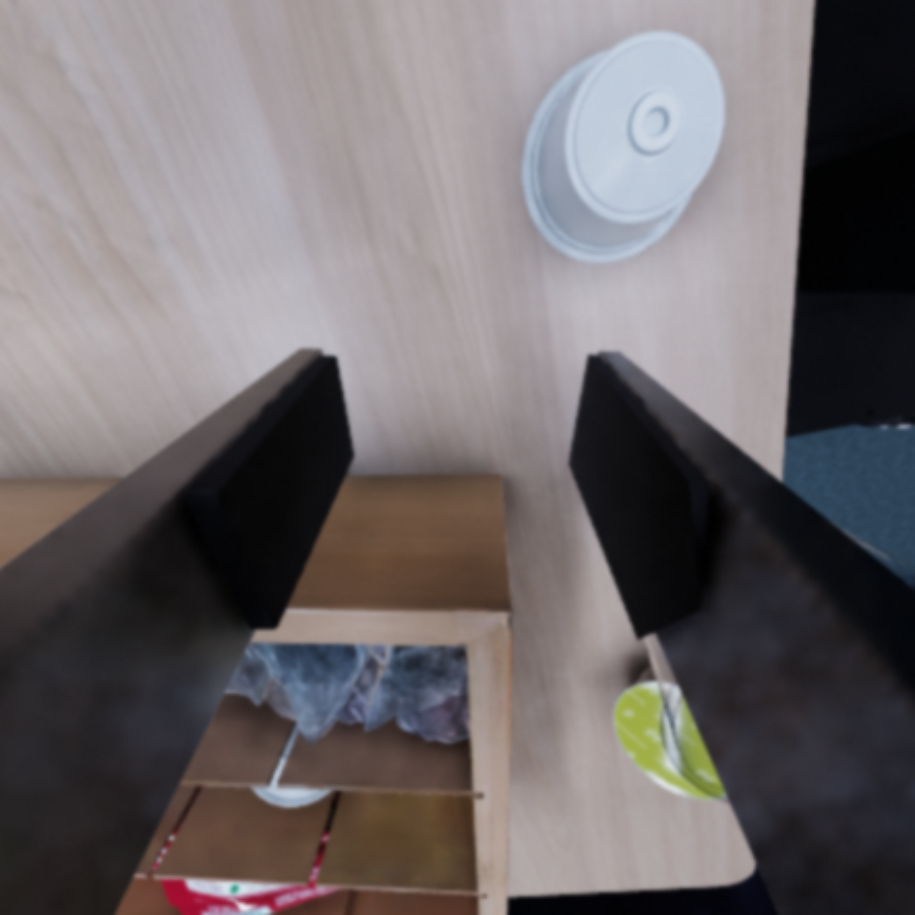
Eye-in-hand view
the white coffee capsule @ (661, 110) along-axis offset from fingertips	4.4 centimeters
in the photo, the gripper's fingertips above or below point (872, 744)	above
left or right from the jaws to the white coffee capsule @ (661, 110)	right
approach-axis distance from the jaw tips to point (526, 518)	5.8 centimeters
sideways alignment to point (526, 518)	right: 2.8 centimeters
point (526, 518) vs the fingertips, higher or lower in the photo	lower
